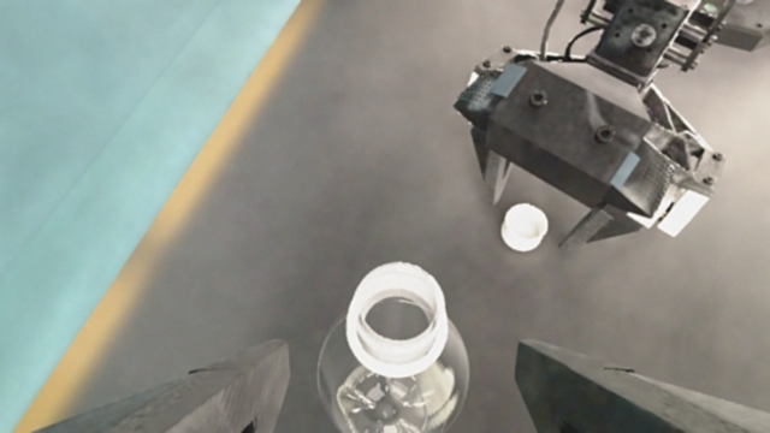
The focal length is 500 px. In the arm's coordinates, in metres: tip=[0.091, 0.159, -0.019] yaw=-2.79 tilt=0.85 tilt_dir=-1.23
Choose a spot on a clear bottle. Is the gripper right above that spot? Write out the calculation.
Clear bottle: at (397, 380)
Spot straight below the gripper: (399, 365)
Error right in the picture ≈ 0.000 m
Error up in the picture ≈ -0.002 m
Picture right, in the arm's axes = (cos(yaw), sin(yaw)) = (cos(-2.79), sin(-2.79)) = (-0.939, -0.344)
Picture up, in the arm's axes = (-sin(yaw), cos(yaw)) = (0.344, -0.939)
Move = error right × picture right + error up × picture up = 0.000 × (-0.939, -0.344) + (-0.002) × (0.344, -0.939) = (-0.001, 0.002) m
New position = tip + move = (0.091, 0.159) + (-0.001, 0.002) = (0.090, 0.161) m
Length of the move = √((-0.001)² + 0.002²) = 0.002 m
Lined up (within 0.02 m)? 0.002 < 0.02, so yes
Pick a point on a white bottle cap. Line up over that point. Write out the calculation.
White bottle cap: at (519, 223)
Spot straight below the gripper: (399, 365)
Error right in the picture ≈ 0.100 m
Error up in the picture ≈ 0.148 m
Picture right, in the arm's axes = (cos(yaw), sin(yaw)) = (cos(-2.79), sin(-2.79)) = (-0.939, -0.344)
Picture up, in the arm's axes = (-sin(yaw), cos(yaw)) = (0.344, -0.939)
Move = error right × picture right + error up × picture up = 0.100 × (-0.939, -0.344) + 0.148 × (0.344, -0.939) = (-0.043, -0.173) m
New position = tip + move = (0.091, 0.159) + (-0.043, -0.173) = (0.048, -0.014) m
Length of the move = √((-0.043)² + (-0.173)²) = 0.178 m
Lined up to begin with (within 0.02 m)? 0.178 ≥ 0.02, so no
